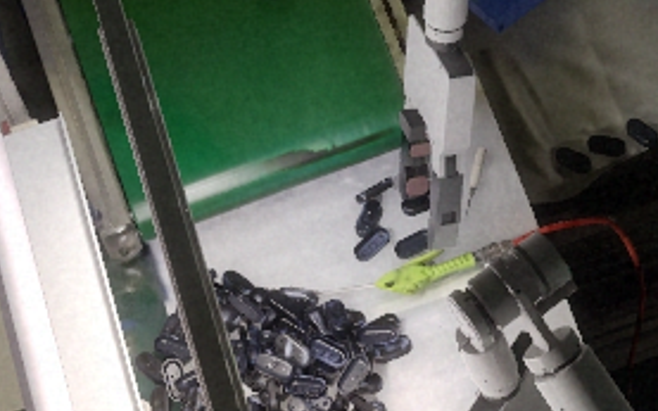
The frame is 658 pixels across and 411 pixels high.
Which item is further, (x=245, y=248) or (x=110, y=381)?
(x=245, y=248)

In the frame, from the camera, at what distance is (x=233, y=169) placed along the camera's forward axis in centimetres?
424.0

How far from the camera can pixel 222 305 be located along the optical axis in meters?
4.184

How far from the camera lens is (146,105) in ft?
12.190

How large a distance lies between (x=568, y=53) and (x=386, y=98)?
0.455 metres

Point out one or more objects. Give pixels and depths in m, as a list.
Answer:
- green air blow gun [407,281]: 4.161 m

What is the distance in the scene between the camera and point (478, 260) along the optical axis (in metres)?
4.170

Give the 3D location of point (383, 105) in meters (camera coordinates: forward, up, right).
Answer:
(4.248, 0.134, 0.074)

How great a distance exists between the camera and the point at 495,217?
166.12 inches

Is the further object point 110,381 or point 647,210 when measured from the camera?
point 647,210

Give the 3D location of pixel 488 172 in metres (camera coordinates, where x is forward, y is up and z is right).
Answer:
(4.262, 0.045, 0.215)

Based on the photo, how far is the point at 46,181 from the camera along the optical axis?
398.1 centimetres

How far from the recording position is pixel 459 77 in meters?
3.968

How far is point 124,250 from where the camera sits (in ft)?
13.923

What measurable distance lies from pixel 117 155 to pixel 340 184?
30.6 centimetres

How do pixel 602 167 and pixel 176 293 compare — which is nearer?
pixel 176 293

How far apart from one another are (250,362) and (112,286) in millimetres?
253

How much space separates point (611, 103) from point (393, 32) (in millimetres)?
413
